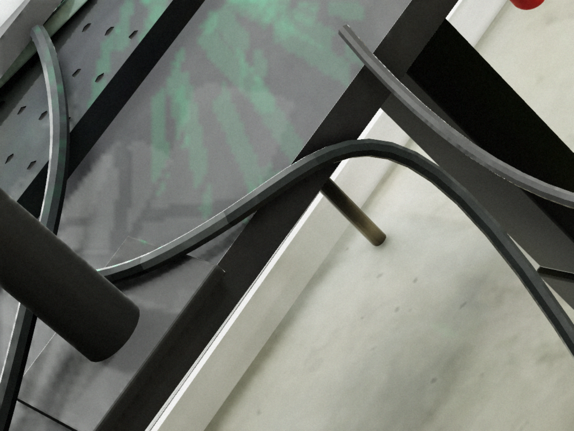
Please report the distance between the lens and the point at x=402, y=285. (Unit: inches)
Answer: 86.4 inches
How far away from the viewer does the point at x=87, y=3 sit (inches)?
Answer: 39.3 inches
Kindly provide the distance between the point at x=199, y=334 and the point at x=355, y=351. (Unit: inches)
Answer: 55.3 inches
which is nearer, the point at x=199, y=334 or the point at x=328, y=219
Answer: the point at x=199, y=334
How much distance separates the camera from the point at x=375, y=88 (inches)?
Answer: 31.5 inches
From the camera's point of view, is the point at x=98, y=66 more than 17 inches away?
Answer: yes
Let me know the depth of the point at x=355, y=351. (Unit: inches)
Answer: 85.6 inches
